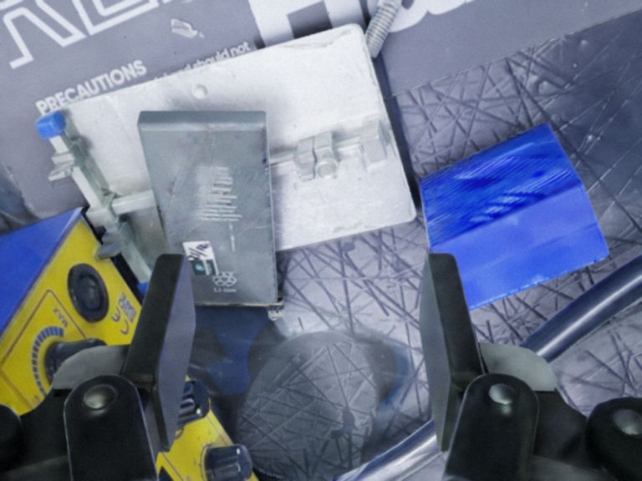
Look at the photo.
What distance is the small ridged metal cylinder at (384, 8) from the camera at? around 23.3 centimeters
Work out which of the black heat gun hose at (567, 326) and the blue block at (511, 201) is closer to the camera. the blue block
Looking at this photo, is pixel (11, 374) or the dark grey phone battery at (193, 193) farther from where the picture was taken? the dark grey phone battery at (193, 193)
